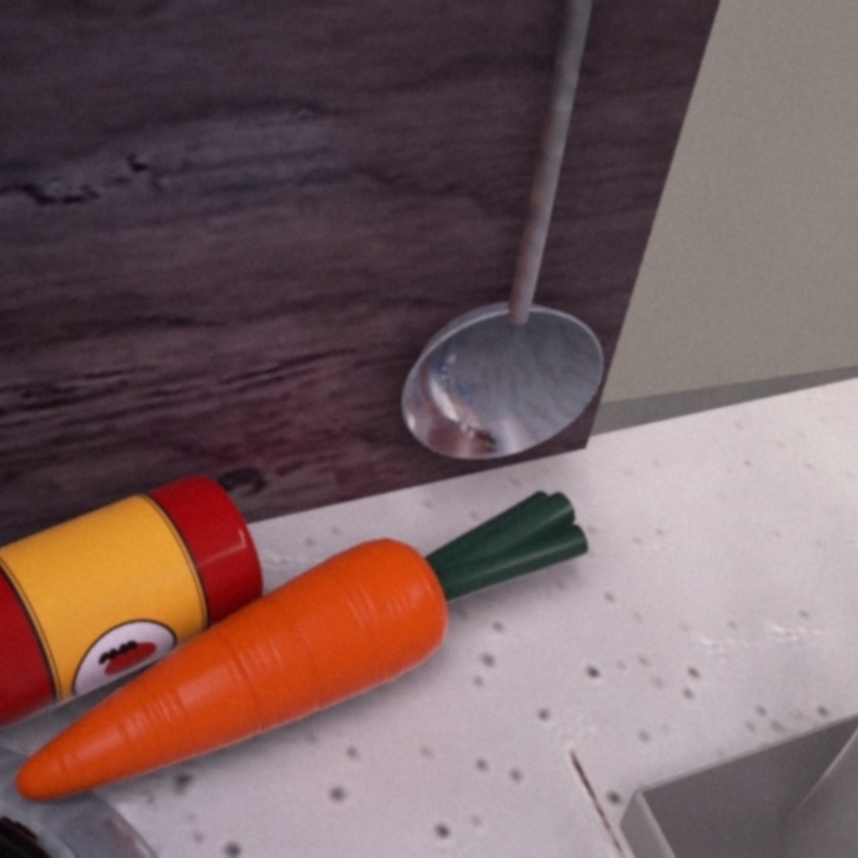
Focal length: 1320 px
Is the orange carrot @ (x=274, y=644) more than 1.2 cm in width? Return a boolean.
True
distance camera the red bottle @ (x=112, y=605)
26.2 cm
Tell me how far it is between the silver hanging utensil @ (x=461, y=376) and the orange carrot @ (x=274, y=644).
7.9 cm
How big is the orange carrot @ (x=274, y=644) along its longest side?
13.0 cm
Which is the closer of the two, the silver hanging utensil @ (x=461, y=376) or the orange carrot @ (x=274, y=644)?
The orange carrot
